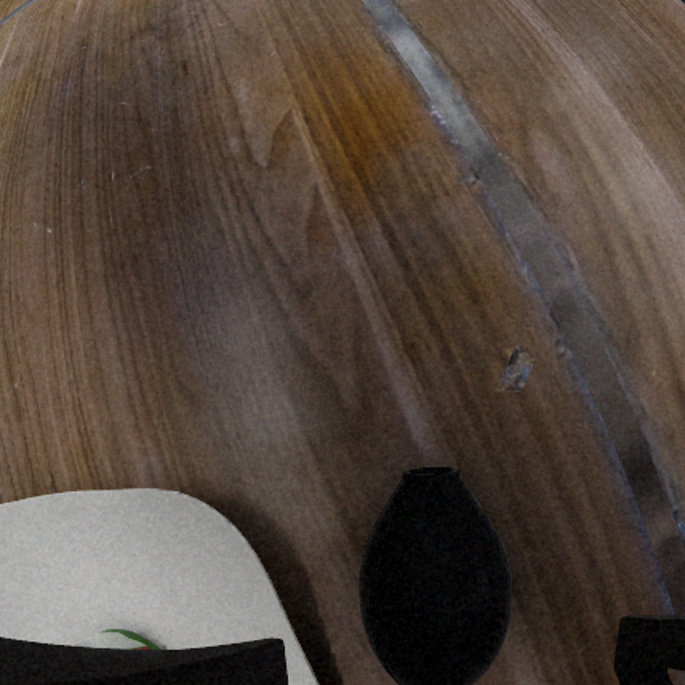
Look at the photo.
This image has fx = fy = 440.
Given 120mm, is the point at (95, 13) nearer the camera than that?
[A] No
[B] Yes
A
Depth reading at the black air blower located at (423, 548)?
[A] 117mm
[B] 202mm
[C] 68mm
A
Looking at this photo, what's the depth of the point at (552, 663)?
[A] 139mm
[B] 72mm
A
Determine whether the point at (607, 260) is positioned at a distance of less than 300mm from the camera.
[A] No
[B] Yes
B
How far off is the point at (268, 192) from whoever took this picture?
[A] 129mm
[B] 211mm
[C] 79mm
B
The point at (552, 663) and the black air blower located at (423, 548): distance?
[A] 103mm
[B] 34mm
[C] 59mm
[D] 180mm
A
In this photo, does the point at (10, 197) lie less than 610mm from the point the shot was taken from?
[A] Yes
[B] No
A
